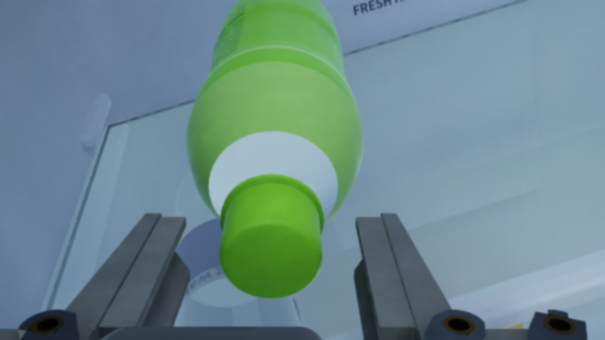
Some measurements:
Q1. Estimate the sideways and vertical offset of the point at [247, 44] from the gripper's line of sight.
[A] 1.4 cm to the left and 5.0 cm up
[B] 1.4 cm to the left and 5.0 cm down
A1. A

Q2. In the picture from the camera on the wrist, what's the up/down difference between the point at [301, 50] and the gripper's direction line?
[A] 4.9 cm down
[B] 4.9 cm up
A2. B

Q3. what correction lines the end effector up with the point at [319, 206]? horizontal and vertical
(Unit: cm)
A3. 1.5 cm to the right and 1.0 cm up.

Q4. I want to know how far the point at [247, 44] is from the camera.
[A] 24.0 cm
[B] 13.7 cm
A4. A

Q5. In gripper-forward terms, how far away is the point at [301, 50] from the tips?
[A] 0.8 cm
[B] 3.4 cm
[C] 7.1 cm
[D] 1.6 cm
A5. C

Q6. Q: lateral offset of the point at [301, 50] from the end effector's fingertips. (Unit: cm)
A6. 0.9 cm to the right.

